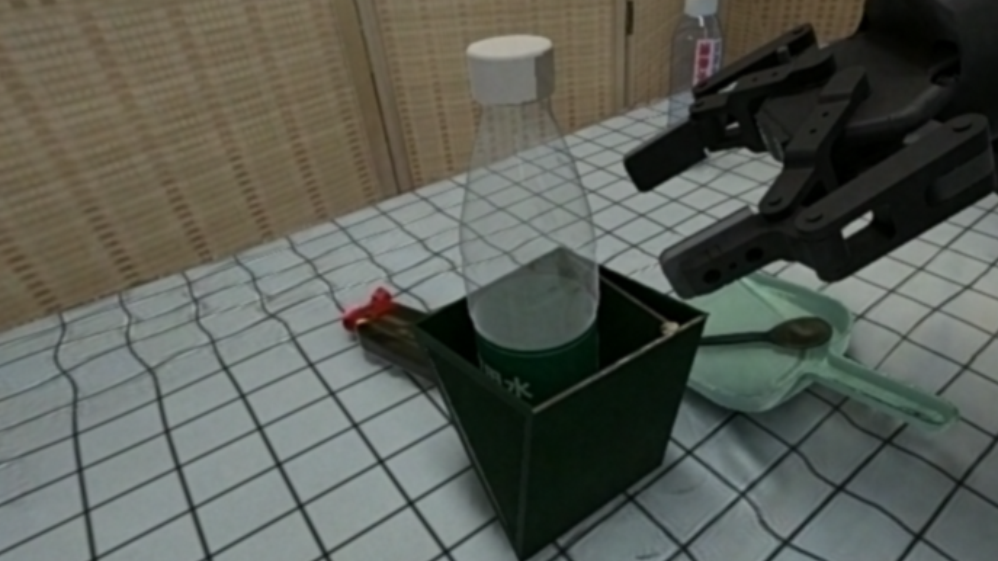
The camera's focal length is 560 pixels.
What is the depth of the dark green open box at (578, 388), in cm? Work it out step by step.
Real span ≈ 13.2 cm
Endpoints: (462, 445), (704, 327)
Apparent span = sqrt((704 - 462)^2 + (445 - 327)^2) = 269 px
Depth = focal length * real span / apparent span = 560 * 13.2 / 269 = 27.5 cm
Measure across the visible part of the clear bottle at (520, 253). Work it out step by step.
Real span ≈ 5.8 cm
Endpoints: (462, 258), (597, 247)
Apparent span = sqrt((597 - 462)^2 + (258 - 247)^2) = 135 px
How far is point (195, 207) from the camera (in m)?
0.727
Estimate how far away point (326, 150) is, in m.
0.776
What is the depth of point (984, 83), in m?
0.184
